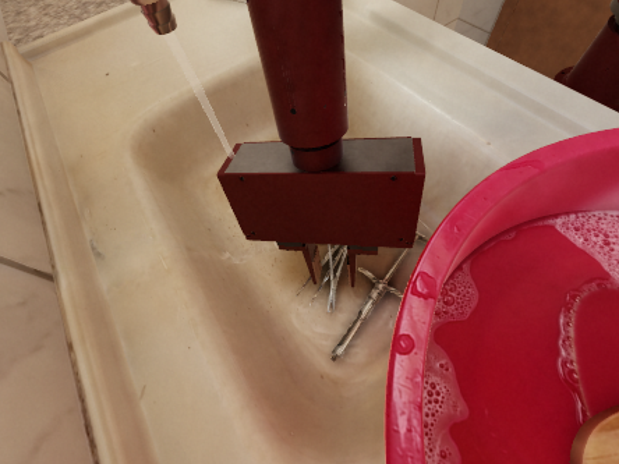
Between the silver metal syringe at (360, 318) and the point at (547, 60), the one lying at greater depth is the point at (547, 60).
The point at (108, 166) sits 33.2 centimeters from the camera.
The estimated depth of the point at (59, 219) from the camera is 27.5 centimeters.
